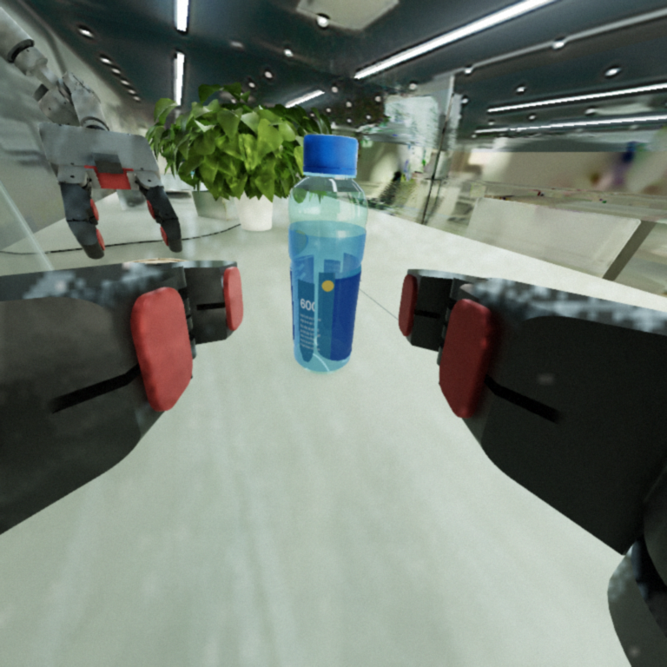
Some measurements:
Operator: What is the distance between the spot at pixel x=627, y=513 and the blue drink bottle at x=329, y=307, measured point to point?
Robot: 192 millimeters
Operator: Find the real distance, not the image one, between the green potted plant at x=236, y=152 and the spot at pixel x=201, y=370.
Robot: 531 millimeters
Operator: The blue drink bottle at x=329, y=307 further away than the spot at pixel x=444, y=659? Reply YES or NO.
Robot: YES
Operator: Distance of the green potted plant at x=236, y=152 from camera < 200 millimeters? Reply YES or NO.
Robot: NO
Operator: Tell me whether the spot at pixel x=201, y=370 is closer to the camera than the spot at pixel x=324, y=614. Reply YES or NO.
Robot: NO
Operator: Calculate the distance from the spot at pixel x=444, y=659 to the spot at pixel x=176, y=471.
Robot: 187 millimeters
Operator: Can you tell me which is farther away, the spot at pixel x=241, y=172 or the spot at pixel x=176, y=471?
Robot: the spot at pixel x=241, y=172
